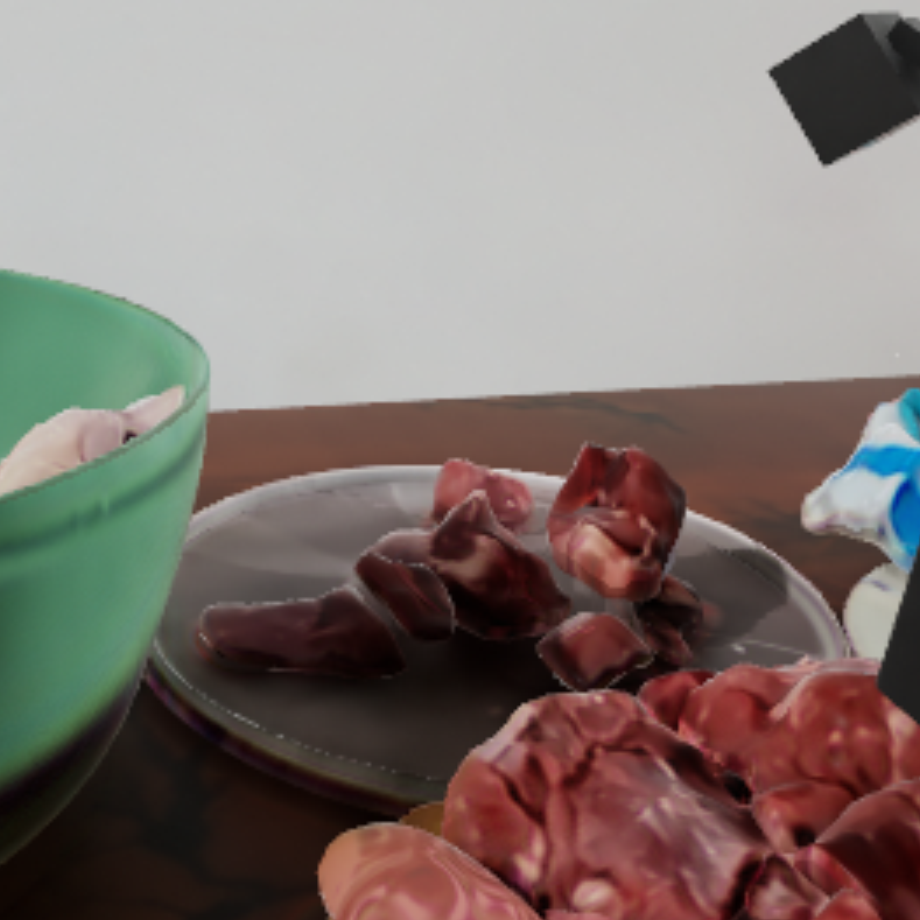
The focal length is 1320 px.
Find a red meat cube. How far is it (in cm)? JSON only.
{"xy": [610, 652], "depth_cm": 45.5}
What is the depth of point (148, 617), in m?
0.347
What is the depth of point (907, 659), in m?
0.281
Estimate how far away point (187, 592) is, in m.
0.521
